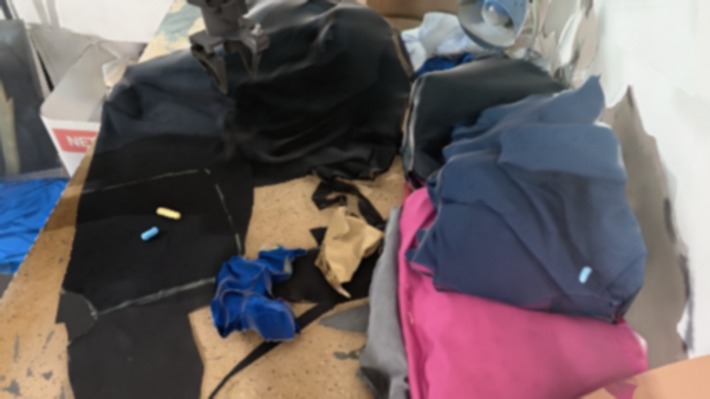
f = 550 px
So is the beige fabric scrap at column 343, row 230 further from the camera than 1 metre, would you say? No.
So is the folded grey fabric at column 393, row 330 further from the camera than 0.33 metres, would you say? Yes.
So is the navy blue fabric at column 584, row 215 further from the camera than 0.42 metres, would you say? Yes.
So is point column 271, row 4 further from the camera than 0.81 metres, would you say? Yes.
